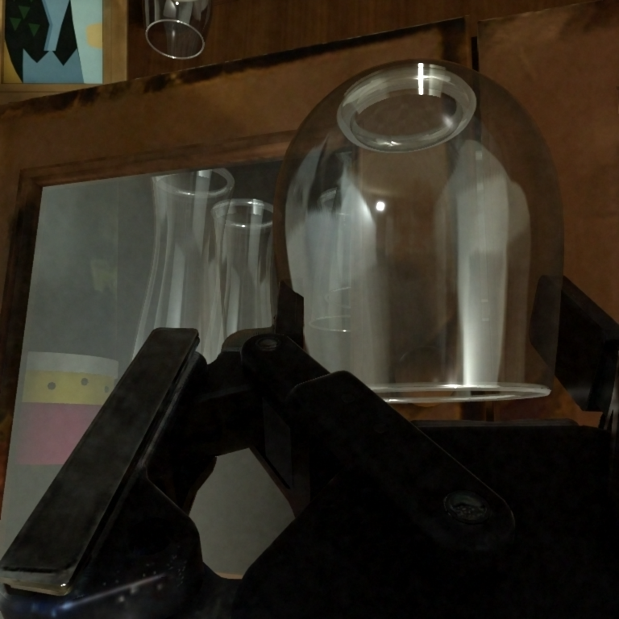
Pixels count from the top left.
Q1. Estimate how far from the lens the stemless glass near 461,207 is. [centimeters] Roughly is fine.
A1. Close to 12 cm.

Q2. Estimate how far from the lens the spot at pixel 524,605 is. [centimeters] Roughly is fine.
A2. Close to 6 cm.

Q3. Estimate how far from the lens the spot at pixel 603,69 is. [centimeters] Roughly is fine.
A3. Close to 25 cm.

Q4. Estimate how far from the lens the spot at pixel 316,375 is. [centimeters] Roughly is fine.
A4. Close to 10 cm.

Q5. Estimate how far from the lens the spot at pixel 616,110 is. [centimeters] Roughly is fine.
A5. Close to 25 cm.

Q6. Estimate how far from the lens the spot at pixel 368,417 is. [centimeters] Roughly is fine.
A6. Close to 9 cm.

